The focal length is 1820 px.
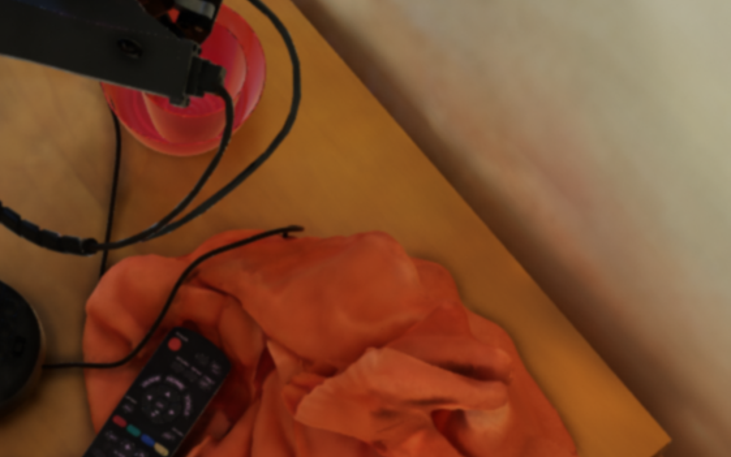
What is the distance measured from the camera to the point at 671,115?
1.07 meters

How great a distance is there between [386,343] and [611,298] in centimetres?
24.0

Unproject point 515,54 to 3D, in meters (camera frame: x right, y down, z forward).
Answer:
(0.098, -0.114, 1.185)

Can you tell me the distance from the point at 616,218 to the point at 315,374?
240 millimetres

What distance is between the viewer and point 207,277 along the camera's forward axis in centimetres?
121.9

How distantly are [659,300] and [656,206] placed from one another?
0.11m

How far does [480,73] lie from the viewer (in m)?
1.25

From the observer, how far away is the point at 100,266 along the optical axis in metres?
1.29

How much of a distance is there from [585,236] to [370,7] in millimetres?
232

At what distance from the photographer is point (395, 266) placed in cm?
115.8

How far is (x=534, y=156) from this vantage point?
4.138 feet

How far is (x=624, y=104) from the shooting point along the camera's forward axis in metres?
1.11

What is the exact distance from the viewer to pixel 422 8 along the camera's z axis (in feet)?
4.12

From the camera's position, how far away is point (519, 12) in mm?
1143

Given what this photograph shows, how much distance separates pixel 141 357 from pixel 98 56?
10.56 inches

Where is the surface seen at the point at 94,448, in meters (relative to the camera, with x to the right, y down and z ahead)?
(-0.181, 0.147, 1.216)

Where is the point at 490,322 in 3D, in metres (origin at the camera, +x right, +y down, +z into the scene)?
(0.089, 0.067, 1.301)

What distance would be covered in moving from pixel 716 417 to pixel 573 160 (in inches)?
8.70
